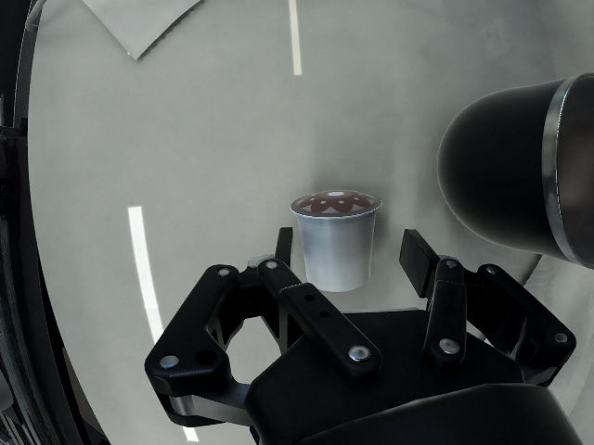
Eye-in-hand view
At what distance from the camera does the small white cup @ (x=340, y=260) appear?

150 mm

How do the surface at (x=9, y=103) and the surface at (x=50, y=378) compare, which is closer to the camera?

The surface at (x=50, y=378)

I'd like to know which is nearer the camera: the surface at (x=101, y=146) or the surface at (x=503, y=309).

The surface at (x=503, y=309)

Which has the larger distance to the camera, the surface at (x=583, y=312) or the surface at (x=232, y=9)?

The surface at (x=583, y=312)

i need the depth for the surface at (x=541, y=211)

83 mm

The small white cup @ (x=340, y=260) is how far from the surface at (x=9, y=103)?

1824 mm

